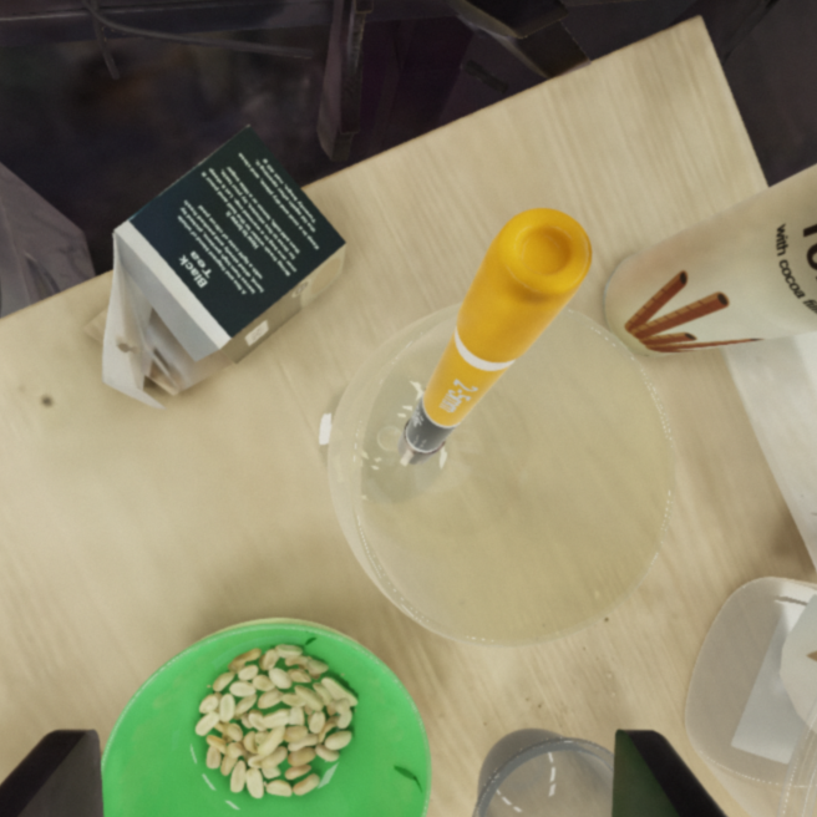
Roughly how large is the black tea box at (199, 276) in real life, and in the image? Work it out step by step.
Physical size ≈ 12.0 cm
Edges: (102, 357), (303, 191)
Size in pixels = √((303 − 102)² + (357 − 191)²) = 261 px
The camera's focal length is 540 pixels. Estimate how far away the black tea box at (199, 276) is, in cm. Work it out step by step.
Depth = focal length × physical size ÷ size in pixels = 540 × 12.0 ÷ 261 = 24.8 cm
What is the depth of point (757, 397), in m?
0.335
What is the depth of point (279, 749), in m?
0.314
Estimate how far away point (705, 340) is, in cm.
28.3
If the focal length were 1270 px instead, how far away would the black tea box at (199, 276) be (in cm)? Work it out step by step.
Depth = focal length × physical size ÷ size in pixels = 1270 × 12.0 ÷ 261 = 58.4 cm
